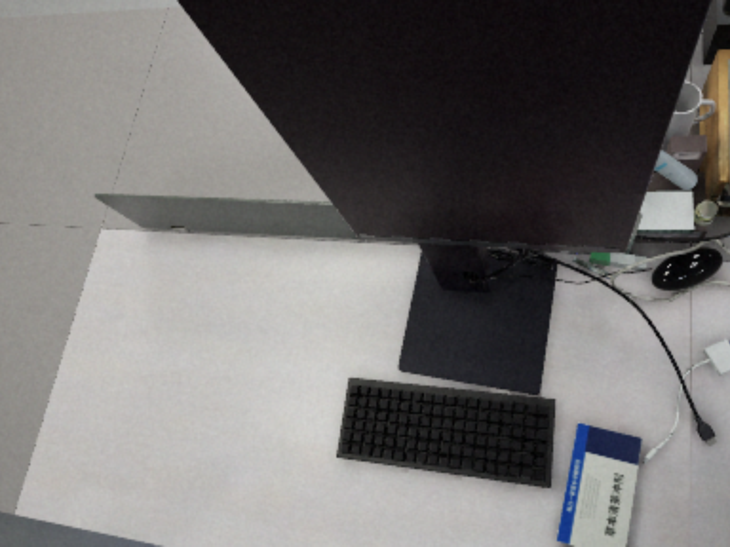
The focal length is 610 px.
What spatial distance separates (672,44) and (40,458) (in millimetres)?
1298

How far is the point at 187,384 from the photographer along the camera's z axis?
120.2 cm

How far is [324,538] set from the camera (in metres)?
1.038

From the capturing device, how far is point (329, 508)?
1051mm

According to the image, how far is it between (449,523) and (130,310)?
77.0 centimetres

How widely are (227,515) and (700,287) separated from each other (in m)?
0.907

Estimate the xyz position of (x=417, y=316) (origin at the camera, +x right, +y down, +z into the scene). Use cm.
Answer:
(9.6, 7.8, 111.0)

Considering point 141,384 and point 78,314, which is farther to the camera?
point 78,314

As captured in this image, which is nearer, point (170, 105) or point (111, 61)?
point (170, 105)

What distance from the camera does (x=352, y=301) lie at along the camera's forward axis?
1.163m

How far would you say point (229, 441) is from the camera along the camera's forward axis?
1141 millimetres

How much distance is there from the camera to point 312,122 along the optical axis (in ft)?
1.936

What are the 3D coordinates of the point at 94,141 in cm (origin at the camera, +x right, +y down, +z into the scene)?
(-64.0, -31.3, 147.7)

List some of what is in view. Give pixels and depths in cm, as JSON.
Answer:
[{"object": "black cable", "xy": [710, 433], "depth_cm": 91.5}, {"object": "black mouse", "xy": [698, 261], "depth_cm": 97.1}, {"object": "white box", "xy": [603, 521], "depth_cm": 91.0}, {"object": "keyboard", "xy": [461, 435], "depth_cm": 100.1}]

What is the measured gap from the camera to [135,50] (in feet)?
5.046

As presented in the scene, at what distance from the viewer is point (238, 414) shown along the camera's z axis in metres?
1.153

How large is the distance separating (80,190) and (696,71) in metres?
1.328

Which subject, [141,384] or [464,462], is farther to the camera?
[141,384]
